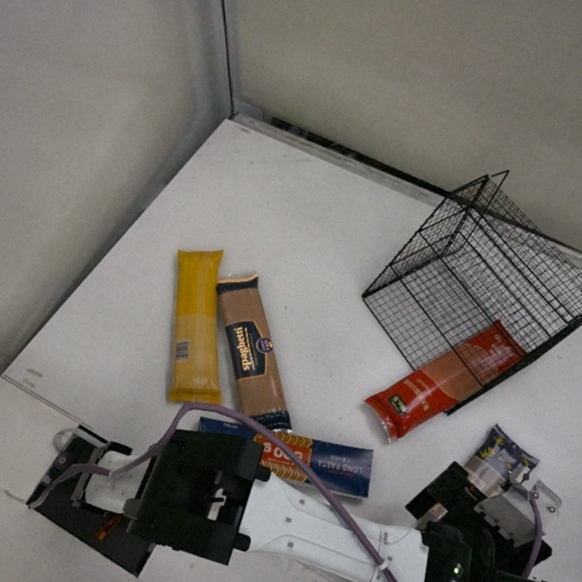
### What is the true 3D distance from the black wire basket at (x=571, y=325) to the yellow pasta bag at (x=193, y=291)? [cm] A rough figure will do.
59 centimeters

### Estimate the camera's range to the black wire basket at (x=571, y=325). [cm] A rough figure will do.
66 centimeters

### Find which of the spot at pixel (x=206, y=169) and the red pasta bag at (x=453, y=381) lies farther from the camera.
the spot at pixel (x=206, y=169)

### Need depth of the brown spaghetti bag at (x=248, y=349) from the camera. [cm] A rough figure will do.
84 centimeters

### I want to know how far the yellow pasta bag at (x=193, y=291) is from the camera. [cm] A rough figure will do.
89 centimeters

